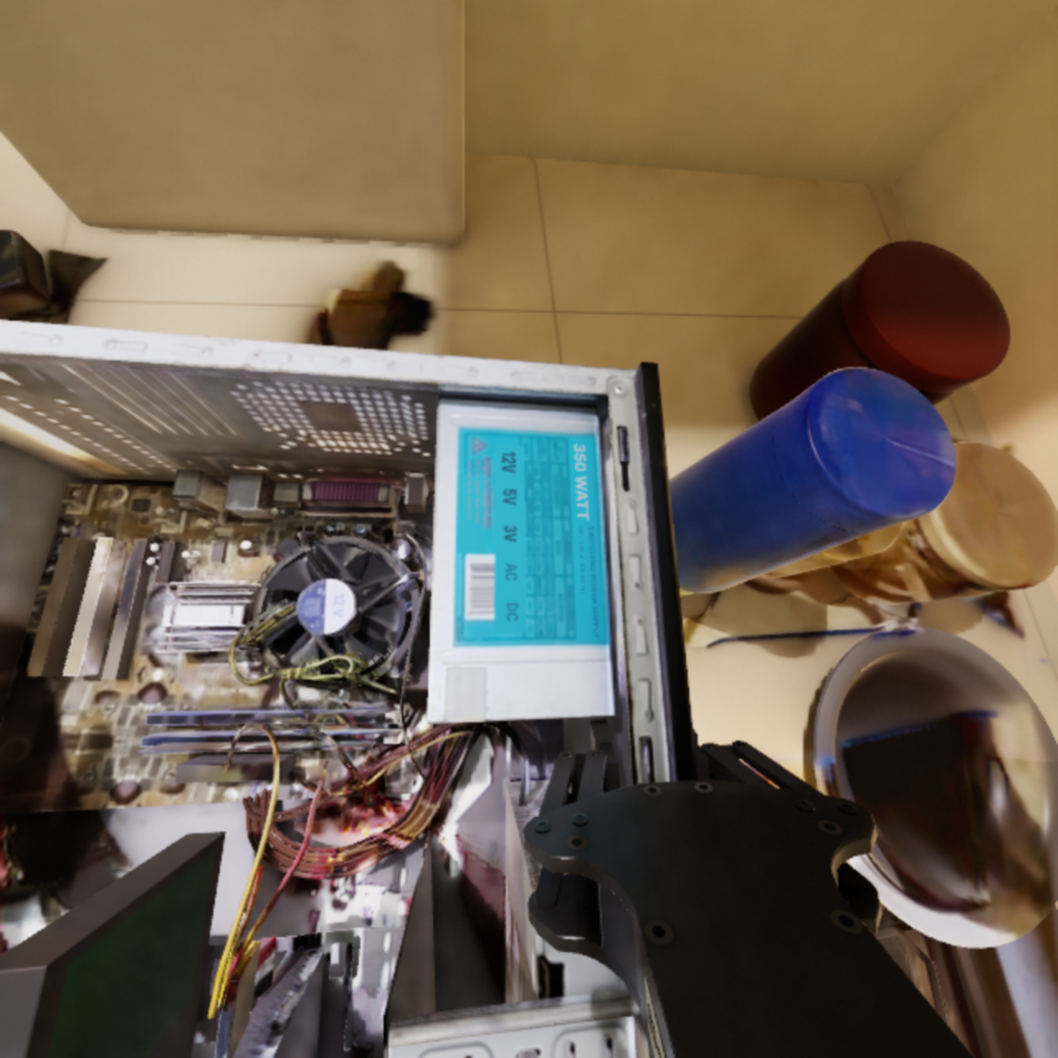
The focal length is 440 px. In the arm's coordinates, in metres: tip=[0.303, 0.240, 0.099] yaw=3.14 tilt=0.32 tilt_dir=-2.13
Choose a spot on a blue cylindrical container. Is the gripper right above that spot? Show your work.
Blue cylindrical container: at (726, 501)
Where the gripper would land: (562, 700)
Gap right in the picture ~ 0.062 m
Gap up in the picture ~ 0.104 m
Picture right, in the arm's axes = (cos(yaw), sin(yaw)) = (cos(3.14), sin(3.14)) = (-1.000, 0.002)
Picture up, in the arm's axes = (-sin(yaw), cos(yaw)) = (-0.002, -1.000)
Move = gap right * picture right + gap up * picture up = 0.062 * (-1.000, 0.002) + 0.104 * (-0.002, -1.000) = (-0.062, -0.104) m
Goal = tip + move = (0.303, 0.240) + (-0.062, -0.104) = (0.241, 0.136) m
Length of the move = sqrt((-0.062)**2 + (-0.104)**2) = 0.121 m
Lined up (within 0.02 m)? 0.121 >= 0.02, so no
